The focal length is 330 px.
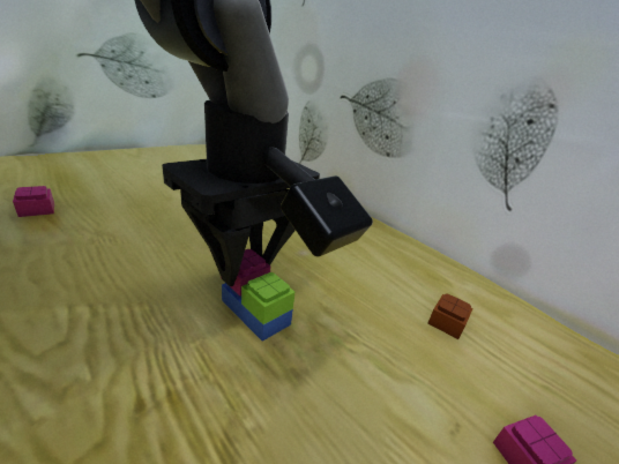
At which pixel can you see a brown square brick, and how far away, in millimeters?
(448, 312), 301 millimeters

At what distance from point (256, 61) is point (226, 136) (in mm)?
53

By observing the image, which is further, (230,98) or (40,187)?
(40,187)

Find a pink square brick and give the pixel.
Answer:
[545, 458]

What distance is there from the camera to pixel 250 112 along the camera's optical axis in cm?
21.0

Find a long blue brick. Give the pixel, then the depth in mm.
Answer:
[250, 321], 283 mm

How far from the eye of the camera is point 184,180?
0.223 m

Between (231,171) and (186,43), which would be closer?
(186,43)

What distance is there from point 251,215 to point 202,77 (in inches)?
3.67

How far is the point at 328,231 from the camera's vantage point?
7.07 inches

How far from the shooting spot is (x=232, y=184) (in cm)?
22.9

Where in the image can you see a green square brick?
(263,289)

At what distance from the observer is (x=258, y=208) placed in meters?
0.238

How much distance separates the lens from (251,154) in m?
0.224

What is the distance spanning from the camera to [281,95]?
0.694ft

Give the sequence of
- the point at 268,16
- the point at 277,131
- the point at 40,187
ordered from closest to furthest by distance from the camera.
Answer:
1. the point at 268,16
2. the point at 277,131
3. the point at 40,187

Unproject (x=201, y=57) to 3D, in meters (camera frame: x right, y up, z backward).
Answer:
(-0.056, 0.091, -0.180)

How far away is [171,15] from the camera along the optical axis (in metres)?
0.166

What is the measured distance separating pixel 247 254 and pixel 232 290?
0.034m

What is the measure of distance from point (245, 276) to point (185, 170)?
9.7cm

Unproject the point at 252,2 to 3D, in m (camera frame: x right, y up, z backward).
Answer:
(-0.027, 0.110, -0.165)
